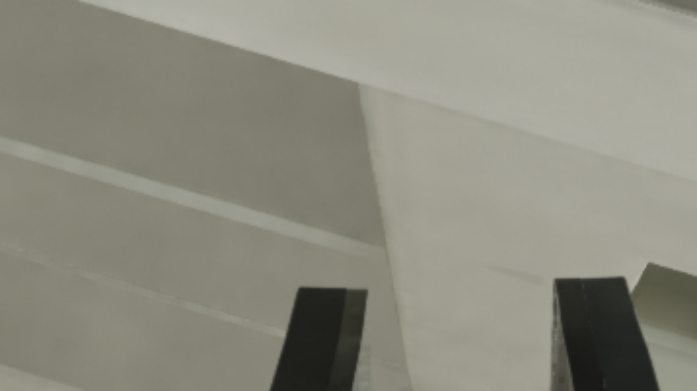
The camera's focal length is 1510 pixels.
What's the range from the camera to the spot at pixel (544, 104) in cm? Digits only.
20.8
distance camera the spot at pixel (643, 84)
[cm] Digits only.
19.0
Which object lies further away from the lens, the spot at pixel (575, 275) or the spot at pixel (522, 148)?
spot at pixel (575, 275)
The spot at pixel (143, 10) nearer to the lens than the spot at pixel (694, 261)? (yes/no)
Yes
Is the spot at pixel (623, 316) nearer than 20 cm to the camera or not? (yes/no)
Yes
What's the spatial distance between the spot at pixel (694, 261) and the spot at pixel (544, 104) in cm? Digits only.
6.9
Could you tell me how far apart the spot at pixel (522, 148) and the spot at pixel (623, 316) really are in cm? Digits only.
9.9
